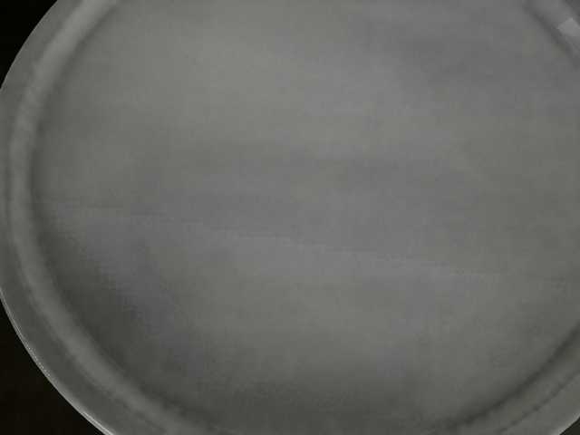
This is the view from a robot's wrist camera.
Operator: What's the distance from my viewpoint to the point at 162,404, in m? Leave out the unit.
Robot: 0.08
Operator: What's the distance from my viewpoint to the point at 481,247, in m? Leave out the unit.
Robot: 0.08
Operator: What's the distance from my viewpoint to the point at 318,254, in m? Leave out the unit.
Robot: 0.08
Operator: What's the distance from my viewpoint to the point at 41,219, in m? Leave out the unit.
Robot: 0.08
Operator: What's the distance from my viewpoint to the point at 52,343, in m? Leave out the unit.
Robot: 0.08
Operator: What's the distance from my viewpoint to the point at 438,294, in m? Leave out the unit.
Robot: 0.08
